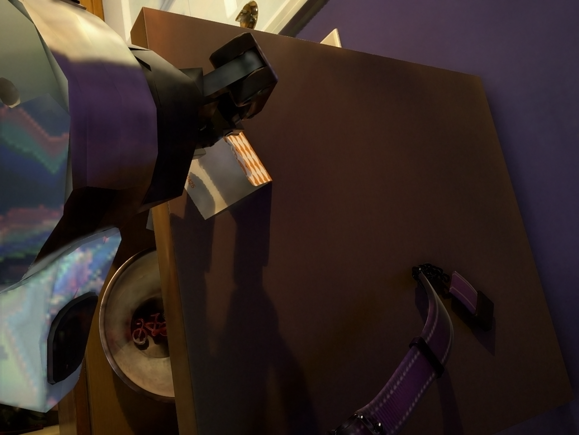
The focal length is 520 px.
(1) How far does the camera sit from the spot at x=207, y=40, in centimetres? Round it. Write numbers in words.
Solution: Forty-one centimetres
(2) How far does the camera sit from the spot at x=411, y=155, in centimetres? Round it. Write numbers in words.
Solution: Fifty centimetres
(3) How far does the camera sit from the spot at x=168, y=386, in centimetres? Round it. Write numbers in words.
Solution: Sixty-six centimetres
(4) How far does the camera sit from the spot at x=32, y=276, in centimetres? Round it. Write numbers in words.
Solution: Fourteen centimetres
(5) How far does the camera sit from the spot at x=84, y=205, in centimetres? Round it. Write numbers in words.
Solution: Thirteen centimetres
